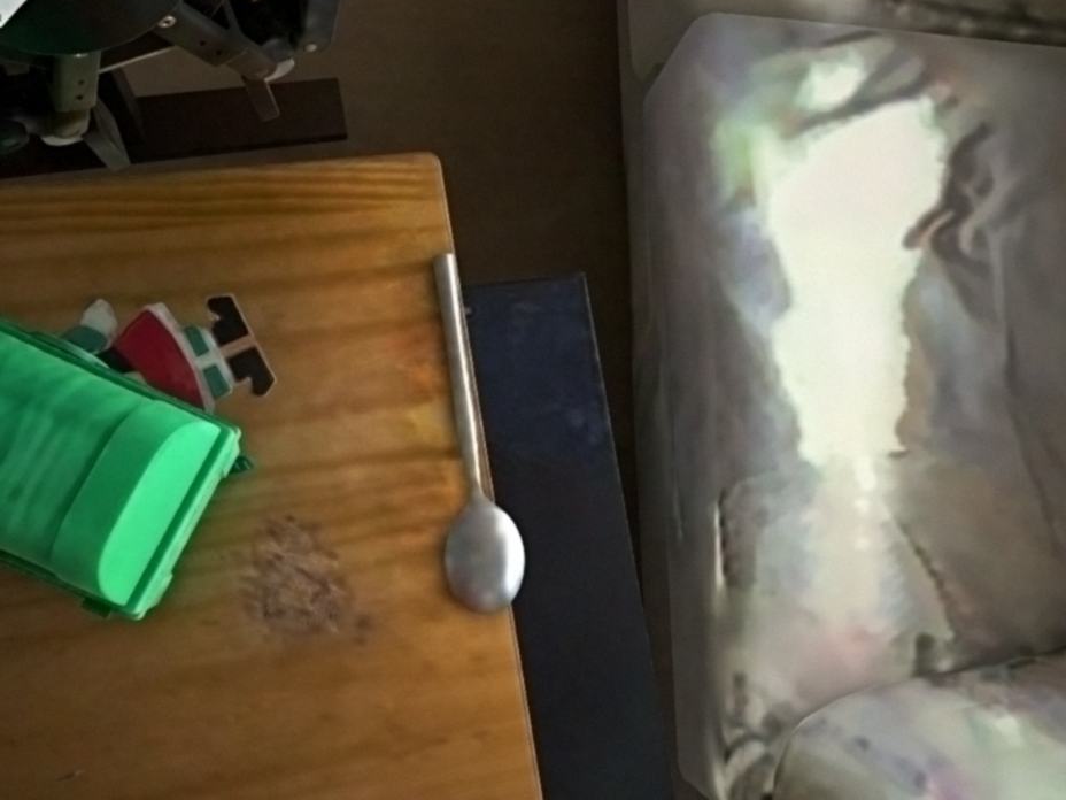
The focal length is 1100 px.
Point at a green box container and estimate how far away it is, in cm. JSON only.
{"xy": [131, 450], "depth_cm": 36.3}
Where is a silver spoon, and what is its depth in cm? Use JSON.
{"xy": [485, 528], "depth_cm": 47.0}
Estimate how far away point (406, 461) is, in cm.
48.3
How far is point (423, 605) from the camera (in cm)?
47.3
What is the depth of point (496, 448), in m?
1.03
